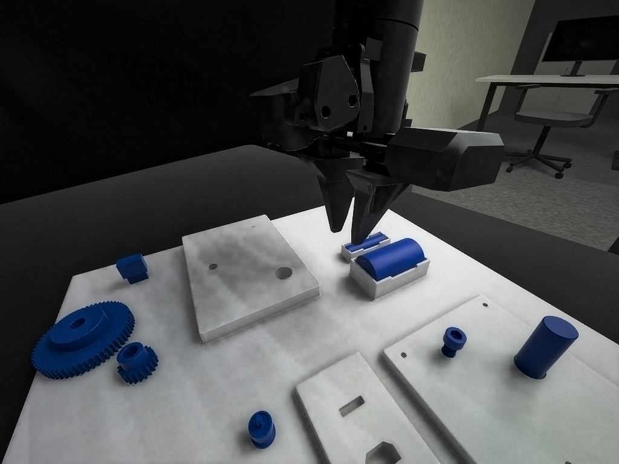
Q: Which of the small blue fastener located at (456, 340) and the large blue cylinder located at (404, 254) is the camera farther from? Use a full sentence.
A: Between the large blue cylinder located at (404, 254) and the small blue fastener located at (456, 340), the one that lies farther from the camera is the large blue cylinder.
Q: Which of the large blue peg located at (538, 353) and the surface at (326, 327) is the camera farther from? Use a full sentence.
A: Between the surface at (326, 327) and the large blue peg located at (538, 353), the one that lies farther from the camera is the surface at (326, 327).
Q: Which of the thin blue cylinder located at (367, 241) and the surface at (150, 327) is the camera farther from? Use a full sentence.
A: Between the surface at (150, 327) and the thin blue cylinder located at (367, 241), the one that lies farther from the camera is the thin blue cylinder located at (367, 241).
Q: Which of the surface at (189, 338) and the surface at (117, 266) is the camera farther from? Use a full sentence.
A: Between the surface at (117, 266) and the surface at (189, 338), the one that lies farther from the camera is the surface at (117, 266).
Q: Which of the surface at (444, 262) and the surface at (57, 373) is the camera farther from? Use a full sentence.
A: Between the surface at (57, 373) and the surface at (444, 262), the one that lies farther from the camera is the surface at (444, 262).
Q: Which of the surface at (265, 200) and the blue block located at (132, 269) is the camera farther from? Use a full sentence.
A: Between the blue block located at (132, 269) and the surface at (265, 200), the one that lies farther from the camera is the surface at (265, 200).
